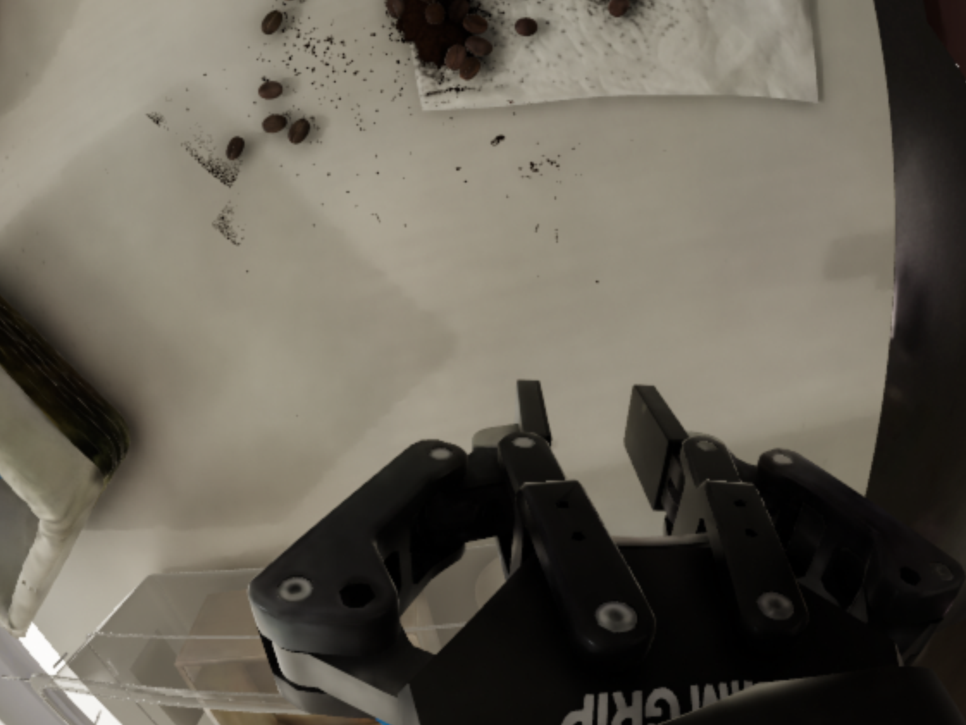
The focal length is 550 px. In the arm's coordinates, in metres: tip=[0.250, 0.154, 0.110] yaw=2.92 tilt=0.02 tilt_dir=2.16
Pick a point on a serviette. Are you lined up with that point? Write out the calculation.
Serviette: at (710, 6)
Where the gripper would land: (549, 330)
Error right in the image ≈ 0.062 m
Error up in the image ≈ 0.151 m
Image right, in the arm's axes = (cos(yaw), sin(yaw)) = (cos(2.92), sin(2.92)) = (-0.976, 0.220)
Image up, in the arm's axes = (-sin(yaw), cos(yaw)) = (-0.220, -0.976)
Move = error right × image right + error up × image up = 0.062 × (-0.976, 0.220) + 0.151 × (-0.220, -0.976) = (-0.094, -0.134) m
Goal = tip + move = (0.250, 0.154) + (-0.094, -0.134) = (0.156, 0.020) m
Length of the move = √((-0.094)² + (-0.134)²) = 0.164 m
Lined up (within 0.02 m)? 0.164 ≥ 0.02, so no
